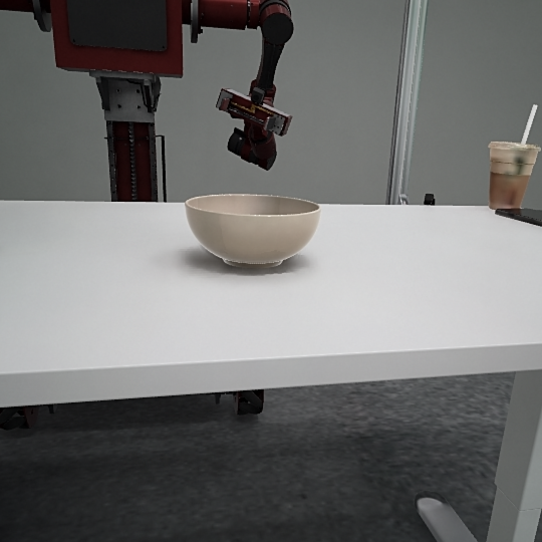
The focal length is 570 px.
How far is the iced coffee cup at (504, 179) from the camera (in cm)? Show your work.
Real size ~ 7.3 cm
Opposite edges: (490, 178), (528, 181)
Size in pixels = sqrt((528 - 490)**2 + (181 - 178)**2) = 38 px
Distance = focal length * real size / size in pixels = 570 * 7.3 / 38 = 109.5 cm
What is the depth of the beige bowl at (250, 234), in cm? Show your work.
Real size ~ 13.3 cm
Opposite edges: (191, 230), (315, 230)
Size in pixels = 315 - 191 = 124 px
Distance = focal length * real size / size in pixels = 570 * 13.3 / 124 = 61.1 cm
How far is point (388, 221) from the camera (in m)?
0.952
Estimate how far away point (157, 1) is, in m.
1.372
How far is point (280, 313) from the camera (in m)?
0.487
